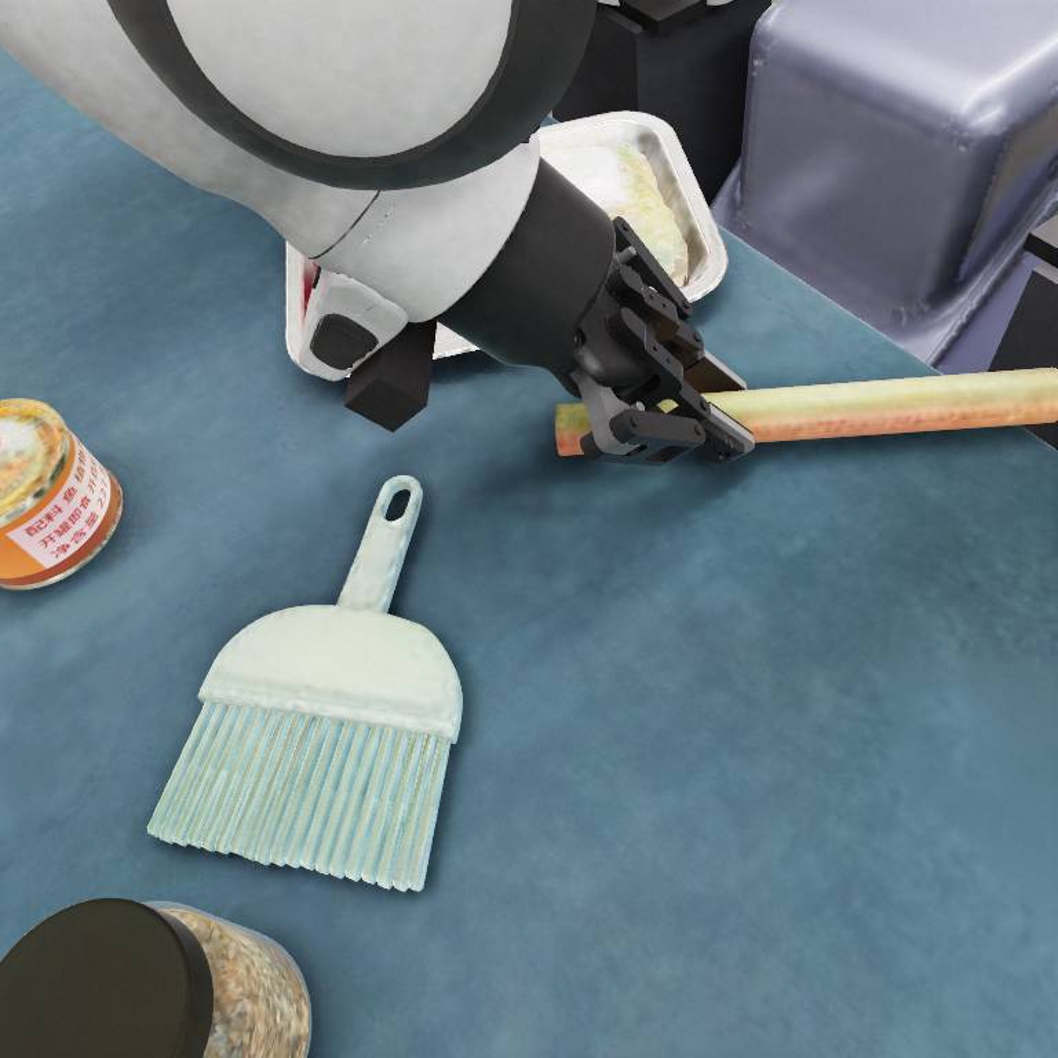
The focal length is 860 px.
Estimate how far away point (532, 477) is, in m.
0.444
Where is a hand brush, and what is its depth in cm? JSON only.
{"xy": [263, 765], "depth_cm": 36.6}
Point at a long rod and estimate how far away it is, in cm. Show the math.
Position in the image: (861, 405)
Opposite edges: (879, 380), (883, 433)
Apparent size = sqrt((883 - 879)^2 + (433 - 380)^2) = 53 px
Actual size ≈ 2.6 cm
Distance from the camera = focal length * actual size / apparent size = 860 * 2.6 / 53 = 42.2 cm
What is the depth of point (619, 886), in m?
0.332
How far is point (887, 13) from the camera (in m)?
0.577
